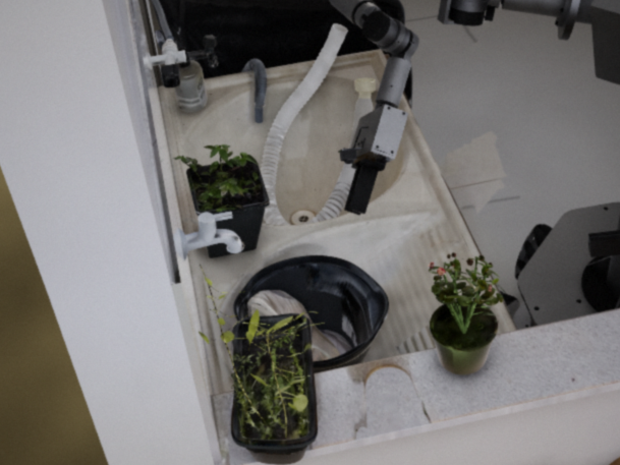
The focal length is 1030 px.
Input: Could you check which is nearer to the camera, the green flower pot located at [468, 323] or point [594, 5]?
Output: The green flower pot located at [468, 323]
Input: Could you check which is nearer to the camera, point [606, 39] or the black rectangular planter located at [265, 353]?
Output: The black rectangular planter located at [265, 353]
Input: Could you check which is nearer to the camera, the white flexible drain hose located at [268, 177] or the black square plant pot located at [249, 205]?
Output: The black square plant pot
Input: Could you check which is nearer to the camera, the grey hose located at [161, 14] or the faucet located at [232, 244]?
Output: The faucet
